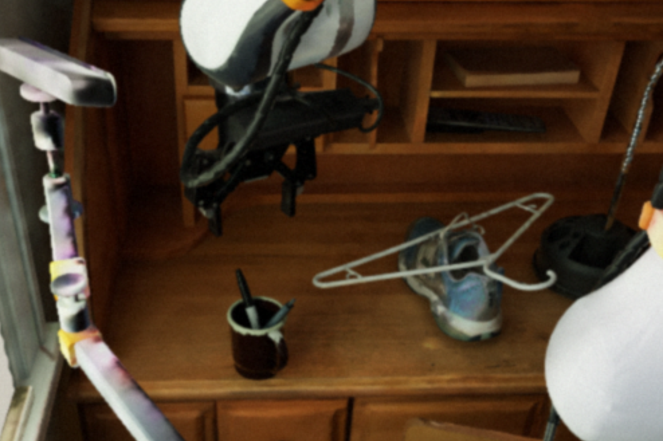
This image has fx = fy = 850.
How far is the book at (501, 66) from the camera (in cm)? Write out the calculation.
Real span ≈ 18.4 cm
Edges: (451, 68), (574, 64)
Span in pixels = √((574 − 451)² + (68 − 64)²) = 123 px
Depth = focal length × real span ÷ span in pixels = 850 × 18.4 ÷ 123 = 127.2 cm
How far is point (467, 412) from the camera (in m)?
1.129
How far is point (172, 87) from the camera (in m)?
1.342
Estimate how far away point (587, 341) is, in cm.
50.2
